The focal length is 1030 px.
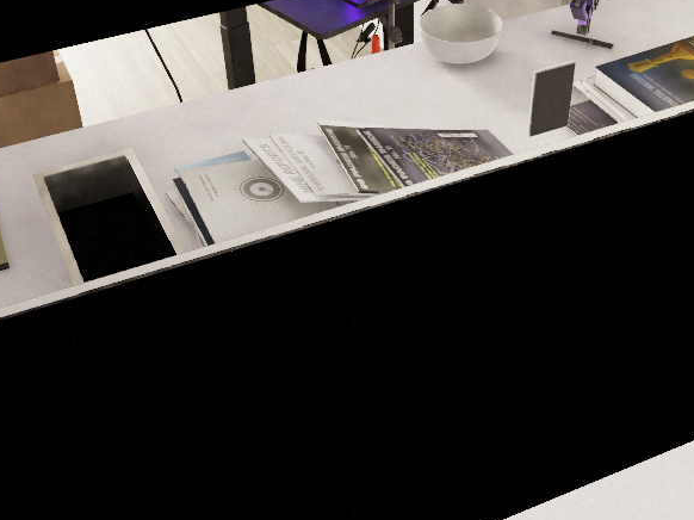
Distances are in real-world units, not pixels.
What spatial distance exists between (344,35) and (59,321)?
2.784 m

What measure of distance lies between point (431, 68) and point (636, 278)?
584mm

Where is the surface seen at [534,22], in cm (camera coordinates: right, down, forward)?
(40.9, -51.8, 224.6)

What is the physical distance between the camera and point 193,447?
172.9cm

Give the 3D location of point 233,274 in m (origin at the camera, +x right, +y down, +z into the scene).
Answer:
(-0.170, 0.022, 1.542)

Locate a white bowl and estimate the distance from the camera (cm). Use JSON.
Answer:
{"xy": [466, 37], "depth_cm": 218.7}

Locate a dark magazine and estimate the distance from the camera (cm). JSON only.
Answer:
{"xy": [360, 172], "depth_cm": 167.3}

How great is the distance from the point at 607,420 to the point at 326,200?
37.59 inches

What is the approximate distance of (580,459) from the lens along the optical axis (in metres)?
2.277

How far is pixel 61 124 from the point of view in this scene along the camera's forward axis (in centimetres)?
310.8

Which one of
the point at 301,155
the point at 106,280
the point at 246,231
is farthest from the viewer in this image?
the point at 301,155

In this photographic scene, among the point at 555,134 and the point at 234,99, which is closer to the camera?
the point at 555,134

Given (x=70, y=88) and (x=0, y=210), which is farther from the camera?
(x=70, y=88)

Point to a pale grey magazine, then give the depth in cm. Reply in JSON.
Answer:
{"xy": [283, 173], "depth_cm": 165.2}

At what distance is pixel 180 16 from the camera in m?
1.259

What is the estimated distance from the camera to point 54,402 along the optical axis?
5.055 feet

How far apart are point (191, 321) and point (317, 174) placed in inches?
12.36

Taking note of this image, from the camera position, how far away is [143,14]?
1.238m

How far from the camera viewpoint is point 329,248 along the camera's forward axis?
1.594 metres

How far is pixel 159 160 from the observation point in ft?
6.167
